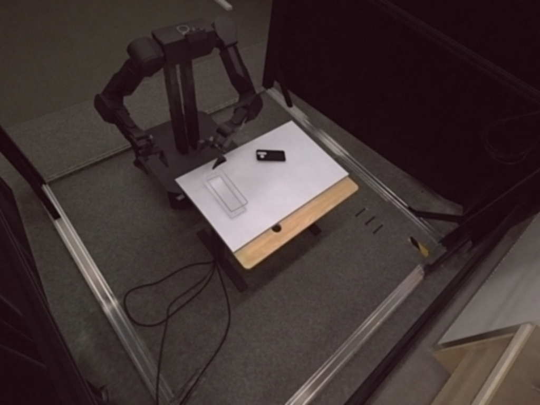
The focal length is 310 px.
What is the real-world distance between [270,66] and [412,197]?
5.439 feet

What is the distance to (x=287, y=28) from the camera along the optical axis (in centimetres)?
253.4

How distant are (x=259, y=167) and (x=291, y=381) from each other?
118.6 centimetres

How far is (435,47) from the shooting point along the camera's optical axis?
5.815 feet

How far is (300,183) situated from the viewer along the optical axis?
1.646 m

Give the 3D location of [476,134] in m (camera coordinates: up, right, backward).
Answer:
(0.425, 1.289, -1.908)

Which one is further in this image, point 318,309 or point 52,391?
point 318,309

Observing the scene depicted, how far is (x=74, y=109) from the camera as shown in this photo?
2538mm

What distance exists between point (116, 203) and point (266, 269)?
112.8 cm

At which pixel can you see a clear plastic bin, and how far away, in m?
[234, 208], 1.507 m

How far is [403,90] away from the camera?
6.931 feet

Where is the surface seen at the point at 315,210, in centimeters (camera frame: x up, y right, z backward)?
(-4.0, 23.4, -159.4)

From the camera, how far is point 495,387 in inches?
44.29

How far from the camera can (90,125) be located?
2472 mm

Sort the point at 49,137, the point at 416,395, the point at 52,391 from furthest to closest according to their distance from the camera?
the point at 49,137, the point at 416,395, the point at 52,391

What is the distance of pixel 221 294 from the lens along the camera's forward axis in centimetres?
188.8

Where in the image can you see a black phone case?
[277,157]

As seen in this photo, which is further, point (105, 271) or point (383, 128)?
point (383, 128)

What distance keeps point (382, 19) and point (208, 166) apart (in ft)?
4.710
